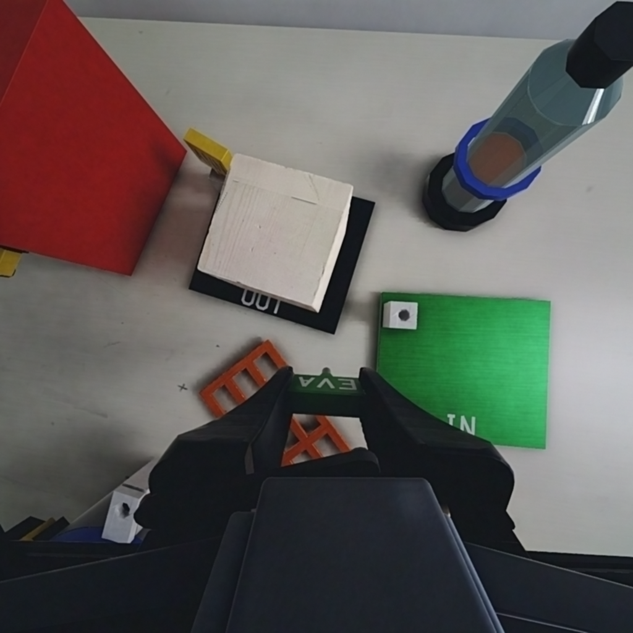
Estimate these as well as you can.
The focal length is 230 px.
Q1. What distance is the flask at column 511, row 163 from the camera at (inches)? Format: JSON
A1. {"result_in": 6}

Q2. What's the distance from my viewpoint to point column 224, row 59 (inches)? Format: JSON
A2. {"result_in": 10}

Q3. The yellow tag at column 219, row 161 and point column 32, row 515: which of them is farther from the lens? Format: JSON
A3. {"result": "point column 32, row 515"}

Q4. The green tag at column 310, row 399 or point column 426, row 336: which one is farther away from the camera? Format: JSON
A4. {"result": "point column 426, row 336"}

